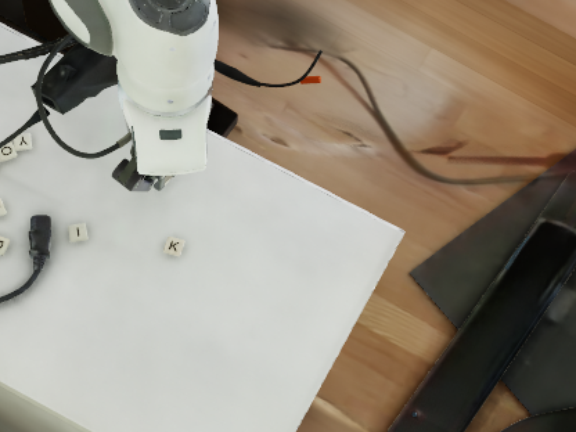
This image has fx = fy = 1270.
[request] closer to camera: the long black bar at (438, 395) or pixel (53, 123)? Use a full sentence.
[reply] Checking the long black bar at (438, 395) against pixel (53, 123), the one with less depth is pixel (53, 123).
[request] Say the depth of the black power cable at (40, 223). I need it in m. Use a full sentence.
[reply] The camera sees the black power cable at (40, 223) at a depth of 1.36 m.
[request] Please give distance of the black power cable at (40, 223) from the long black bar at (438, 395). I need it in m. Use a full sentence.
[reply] The vector from the black power cable at (40, 223) to the long black bar at (438, 395) has a length of 0.81 m.
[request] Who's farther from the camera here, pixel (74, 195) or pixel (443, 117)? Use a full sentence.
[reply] As for pixel (74, 195) and pixel (443, 117), the farther away is pixel (443, 117).
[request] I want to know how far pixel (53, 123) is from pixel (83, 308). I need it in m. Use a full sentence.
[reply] The estimated distance from pixel (83, 308) to pixel (53, 123) is 0.22 m.
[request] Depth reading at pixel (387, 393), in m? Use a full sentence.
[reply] From the lens, pixel (387, 393) is about 1.97 m away.
